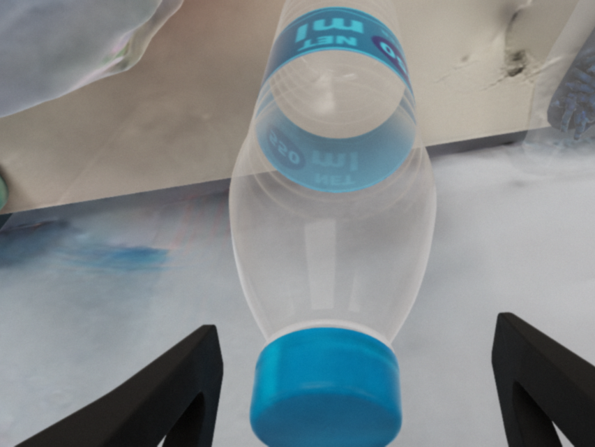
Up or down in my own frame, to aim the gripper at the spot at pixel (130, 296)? To aim directly at the spot at pixel (130, 296), the end effector must shift, in its own frame, down.
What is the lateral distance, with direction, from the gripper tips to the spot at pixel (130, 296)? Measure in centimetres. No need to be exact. Around 14 centimetres to the left.
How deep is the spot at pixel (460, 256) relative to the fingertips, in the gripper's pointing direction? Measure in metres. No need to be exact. 0.14 metres more.
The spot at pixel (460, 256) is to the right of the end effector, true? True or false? True
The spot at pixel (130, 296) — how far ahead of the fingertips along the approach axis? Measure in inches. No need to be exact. The spot at pixel (130, 296) is 6 inches ahead.
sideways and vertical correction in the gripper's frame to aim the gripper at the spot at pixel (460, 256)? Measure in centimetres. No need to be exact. Move 6 centimetres to the right and 7 centimetres down.
